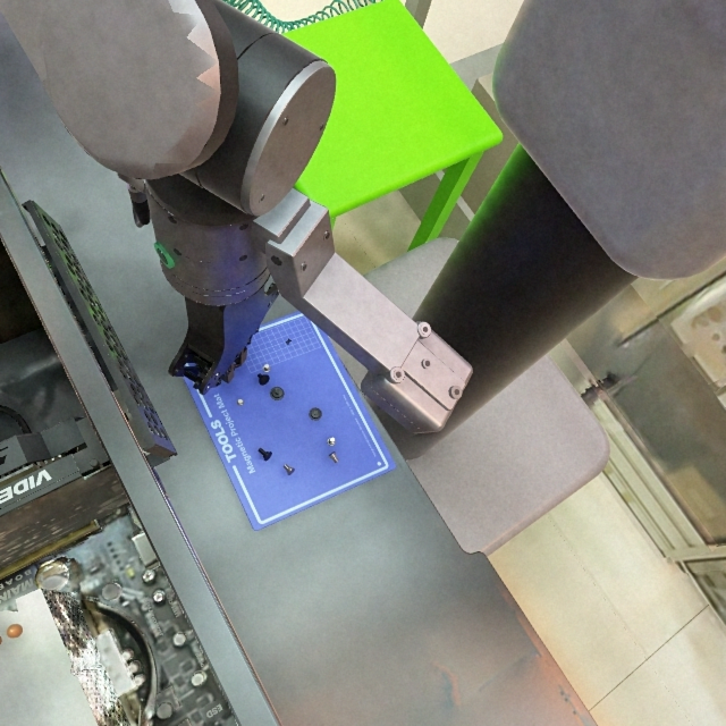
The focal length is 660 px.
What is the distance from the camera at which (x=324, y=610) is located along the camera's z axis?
0.449 meters

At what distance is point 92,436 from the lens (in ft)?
1.106

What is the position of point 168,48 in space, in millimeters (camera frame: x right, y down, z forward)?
(-51, -83, 174)

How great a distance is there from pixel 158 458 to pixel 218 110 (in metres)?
0.200

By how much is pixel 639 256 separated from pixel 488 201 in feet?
0.534

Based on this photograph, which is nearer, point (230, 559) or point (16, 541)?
point (16, 541)

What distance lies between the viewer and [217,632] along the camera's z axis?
0.263 meters

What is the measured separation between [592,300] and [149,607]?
1.201 feet

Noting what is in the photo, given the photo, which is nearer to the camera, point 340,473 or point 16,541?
point 16,541

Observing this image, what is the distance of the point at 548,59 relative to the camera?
1.132 ft

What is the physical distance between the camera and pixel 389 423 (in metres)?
0.867

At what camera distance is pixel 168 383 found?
1.586 ft

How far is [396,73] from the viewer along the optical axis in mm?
1024

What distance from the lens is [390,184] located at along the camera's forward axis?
0.951 metres

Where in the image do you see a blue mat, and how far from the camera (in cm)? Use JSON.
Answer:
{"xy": [283, 429], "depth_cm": 48.5}

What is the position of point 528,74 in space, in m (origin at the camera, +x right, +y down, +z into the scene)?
(0.090, -0.158, 0.362)

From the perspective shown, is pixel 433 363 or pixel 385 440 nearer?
pixel 433 363

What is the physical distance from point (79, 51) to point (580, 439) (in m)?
0.987
